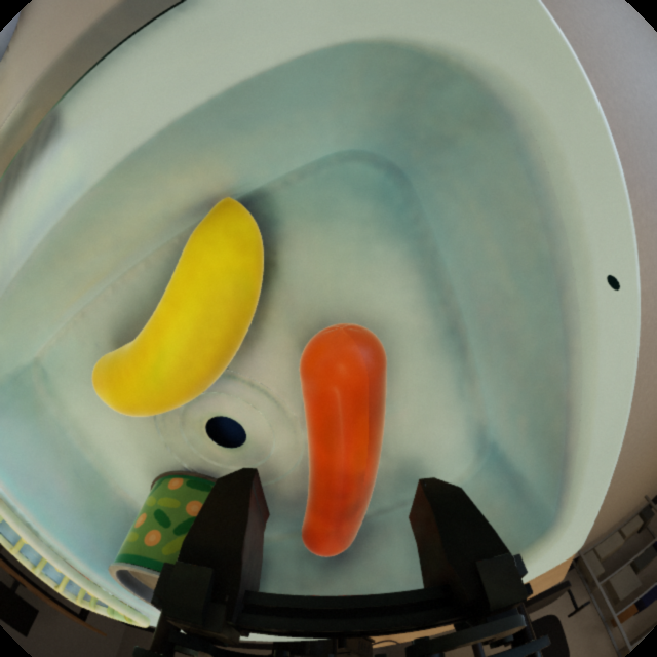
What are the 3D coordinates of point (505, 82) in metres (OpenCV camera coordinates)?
(0.025, -0.035, 0.028)

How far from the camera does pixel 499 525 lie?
0.310 ft

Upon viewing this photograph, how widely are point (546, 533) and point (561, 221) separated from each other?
104 mm

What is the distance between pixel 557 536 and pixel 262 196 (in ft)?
0.501

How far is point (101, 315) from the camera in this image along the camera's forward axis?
0.099 metres

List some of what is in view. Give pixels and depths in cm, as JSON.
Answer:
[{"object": "yellow dish rack", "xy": [139, 616], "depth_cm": 9.6}, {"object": "yellow banana", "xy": [229, 267], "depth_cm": 7.1}]

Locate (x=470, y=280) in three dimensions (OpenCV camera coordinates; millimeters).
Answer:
(40, -13, 78)

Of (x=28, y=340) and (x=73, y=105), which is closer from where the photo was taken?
(x=73, y=105)

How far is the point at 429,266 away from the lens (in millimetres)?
94

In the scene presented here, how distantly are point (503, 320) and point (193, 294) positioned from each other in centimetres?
7.8

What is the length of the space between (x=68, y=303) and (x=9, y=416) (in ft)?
0.290

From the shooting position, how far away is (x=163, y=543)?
0.085m

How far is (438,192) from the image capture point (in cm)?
6.9

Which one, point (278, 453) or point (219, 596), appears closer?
point (219, 596)

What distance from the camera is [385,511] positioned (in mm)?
133

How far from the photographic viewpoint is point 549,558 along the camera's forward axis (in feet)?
0.242

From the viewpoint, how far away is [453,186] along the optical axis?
2.39 inches

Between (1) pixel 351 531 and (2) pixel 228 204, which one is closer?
(2) pixel 228 204
